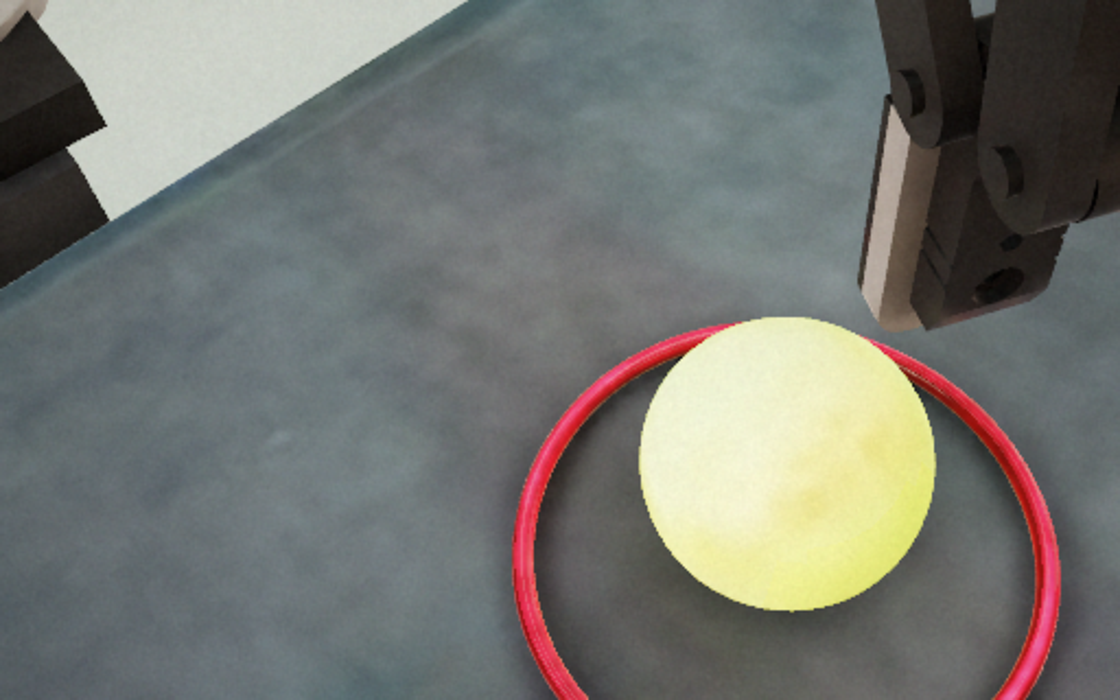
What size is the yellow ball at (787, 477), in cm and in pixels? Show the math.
True size ~ 6.3 cm
Edge pixels: (787, 317), (787, 610)
Size in the image = 610 - 317 = 293 px
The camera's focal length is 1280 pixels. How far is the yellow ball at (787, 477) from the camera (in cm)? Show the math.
Depth = focal length * true size / size in the image = 1280 * 6.3 / 293 = 27.5 cm
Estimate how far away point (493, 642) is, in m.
0.31
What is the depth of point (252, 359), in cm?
36.4
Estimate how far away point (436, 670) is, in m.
0.30
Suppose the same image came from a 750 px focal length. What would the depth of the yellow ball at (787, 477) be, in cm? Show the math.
Depth = focal length * true size / size in the image = 750 * 6.3 / 293 = 16.1 cm
